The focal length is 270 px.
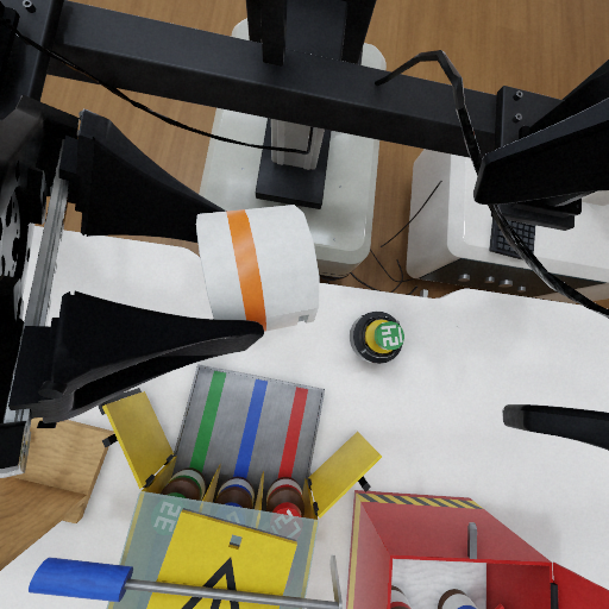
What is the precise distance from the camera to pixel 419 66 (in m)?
1.367

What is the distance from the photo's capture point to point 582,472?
37.7cm

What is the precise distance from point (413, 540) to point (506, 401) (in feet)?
0.775

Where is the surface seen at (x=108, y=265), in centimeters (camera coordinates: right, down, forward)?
(-25.5, -5.0, 35.1)

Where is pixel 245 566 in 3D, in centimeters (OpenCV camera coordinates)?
(-5.1, 22.6, 23.2)

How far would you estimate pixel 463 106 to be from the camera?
0.165 m

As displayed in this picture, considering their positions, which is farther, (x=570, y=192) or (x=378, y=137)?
(x=378, y=137)

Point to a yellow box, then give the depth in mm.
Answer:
(243, 414), 335 mm

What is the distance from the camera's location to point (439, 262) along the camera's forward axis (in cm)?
87.9

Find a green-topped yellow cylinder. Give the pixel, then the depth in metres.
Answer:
(378, 336), 0.311 metres

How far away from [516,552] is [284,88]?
0.540 meters

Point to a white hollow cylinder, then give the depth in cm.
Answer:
[264, 244], 11.5 cm

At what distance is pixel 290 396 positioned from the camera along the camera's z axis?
1.129 ft

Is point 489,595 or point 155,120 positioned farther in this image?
point 155,120

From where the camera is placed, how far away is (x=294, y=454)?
13.16 inches

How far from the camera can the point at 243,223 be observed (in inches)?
4.69

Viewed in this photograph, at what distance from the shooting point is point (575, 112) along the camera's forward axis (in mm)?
260

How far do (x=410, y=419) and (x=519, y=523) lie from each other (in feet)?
0.644

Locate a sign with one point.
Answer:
[251,571]

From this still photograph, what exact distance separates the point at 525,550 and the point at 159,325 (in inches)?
15.33

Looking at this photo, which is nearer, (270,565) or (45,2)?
(270,565)
